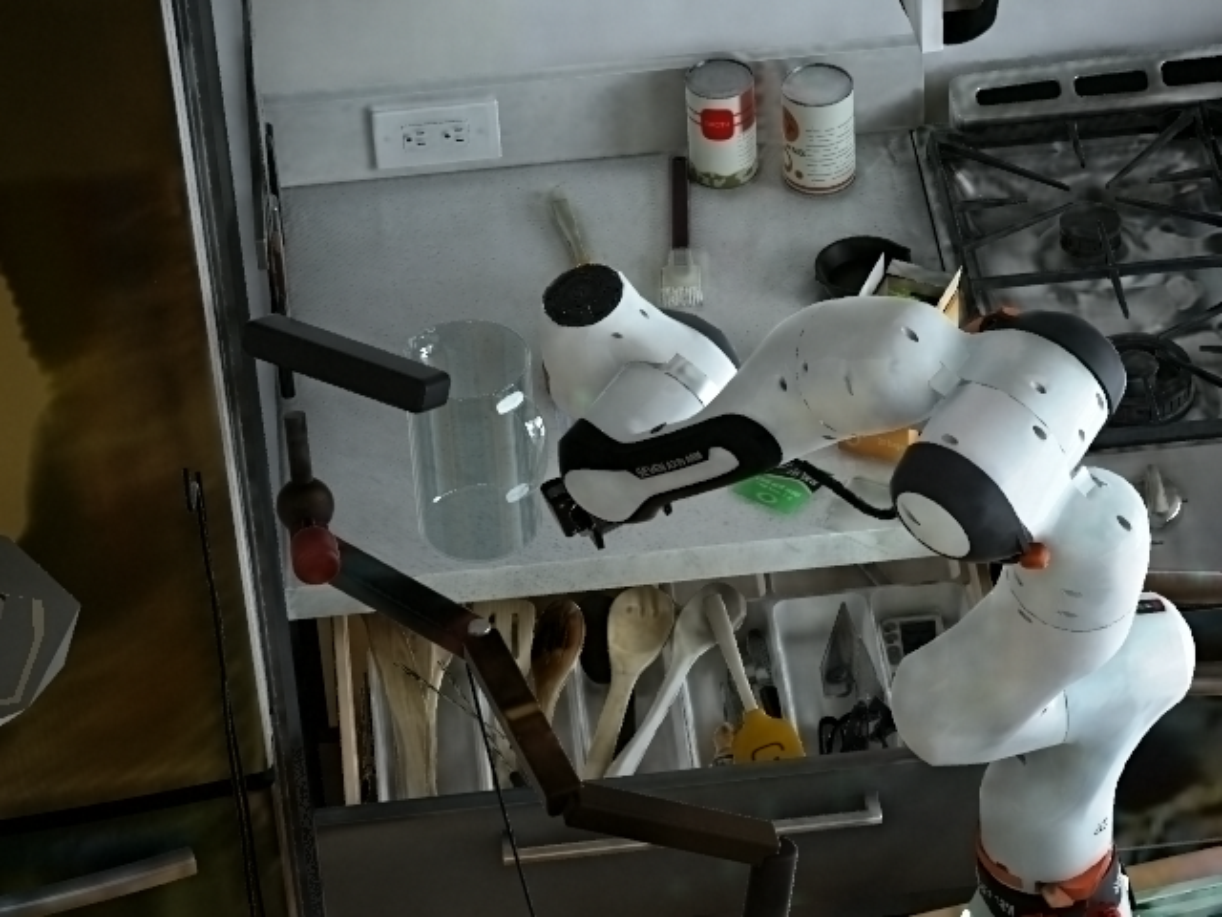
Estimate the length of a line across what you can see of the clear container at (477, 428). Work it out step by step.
True span ≈ 22.6 cm
Endpoints: (467, 319), (491, 563)
Apparent span = √((491 - 467)² + (563 - 319)²) = 245 px
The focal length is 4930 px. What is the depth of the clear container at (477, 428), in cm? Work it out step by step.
Depth = focal length · true span / apparent span = 4930 · 22.6 / 245 = 454.8 cm
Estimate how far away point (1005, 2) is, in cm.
498.3
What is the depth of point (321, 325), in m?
4.84
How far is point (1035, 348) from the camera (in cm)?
377.9
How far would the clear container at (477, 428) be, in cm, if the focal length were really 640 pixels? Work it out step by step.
Depth = focal length · true span / apparent span = 640 · 22.6 / 245 = 59.0 cm
